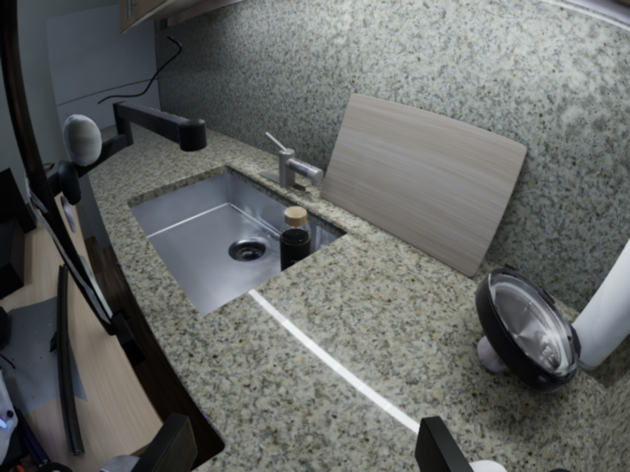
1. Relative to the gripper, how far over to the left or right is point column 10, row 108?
Roughly 36.4 centimeters left.
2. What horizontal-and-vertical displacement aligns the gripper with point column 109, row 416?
32.3 centimeters left and 22.0 centimeters down, then it's aligned.
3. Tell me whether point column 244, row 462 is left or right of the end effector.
Left, that's it.
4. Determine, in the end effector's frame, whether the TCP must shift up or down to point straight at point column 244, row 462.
In the gripper's frame, pointing straight at point column 244, row 462 requires the gripper to move down.
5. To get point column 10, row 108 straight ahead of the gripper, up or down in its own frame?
In the gripper frame, pointing straight at point column 10, row 108 requires the gripper to move up.
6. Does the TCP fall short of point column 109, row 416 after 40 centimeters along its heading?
no
